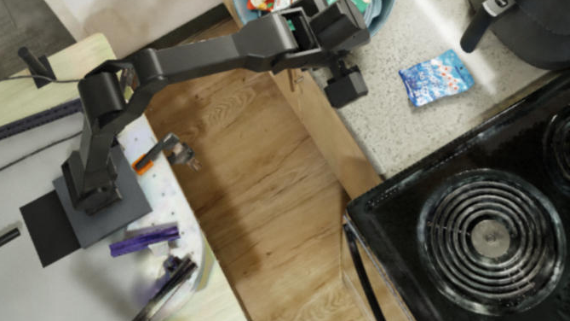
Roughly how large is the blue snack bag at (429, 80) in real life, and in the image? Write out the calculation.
Real size ~ 11.4 cm
Edge pixels: (406, 91), (465, 66)
Size in the image = sqrt((465 - 406)**2 + (91 - 66)**2) = 64 px
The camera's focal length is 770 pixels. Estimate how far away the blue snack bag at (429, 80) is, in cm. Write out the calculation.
Depth = focal length * real size / size in the image = 770 * 11.4 / 64 = 137.2 cm
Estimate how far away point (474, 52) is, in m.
1.419
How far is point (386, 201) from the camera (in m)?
1.288
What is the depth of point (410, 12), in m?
1.463
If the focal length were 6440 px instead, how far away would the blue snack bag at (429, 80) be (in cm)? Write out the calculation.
Depth = focal length * real size / size in the image = 6440 * 11.4 / 64 = 1147.1 cm
